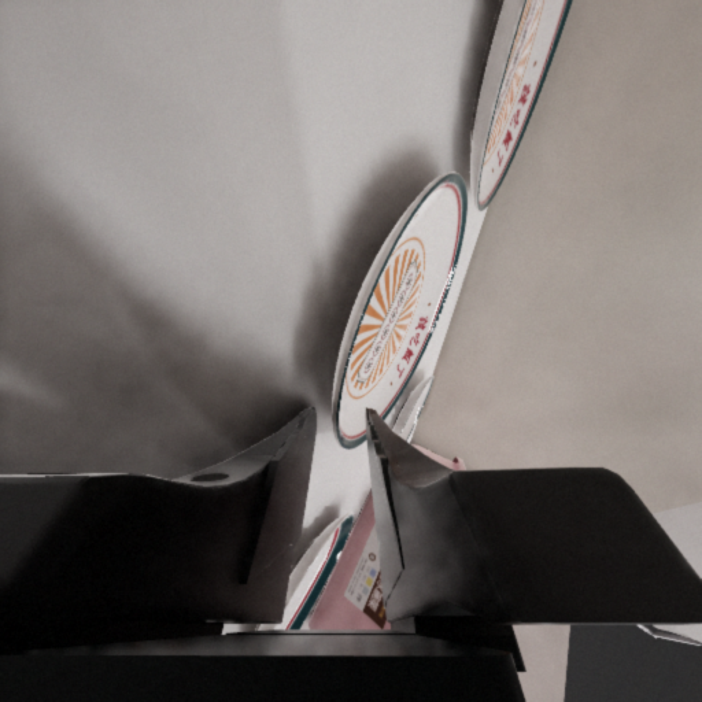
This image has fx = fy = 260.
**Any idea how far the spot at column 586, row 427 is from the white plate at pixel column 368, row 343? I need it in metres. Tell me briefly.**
About 0.631 m, straight-line.

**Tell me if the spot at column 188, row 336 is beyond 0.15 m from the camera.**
No

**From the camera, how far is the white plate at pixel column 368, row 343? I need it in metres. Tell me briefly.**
It's about 0.156 m away.

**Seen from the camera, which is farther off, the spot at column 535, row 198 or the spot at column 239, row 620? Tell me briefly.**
The spot at column 535, row 198 is further.

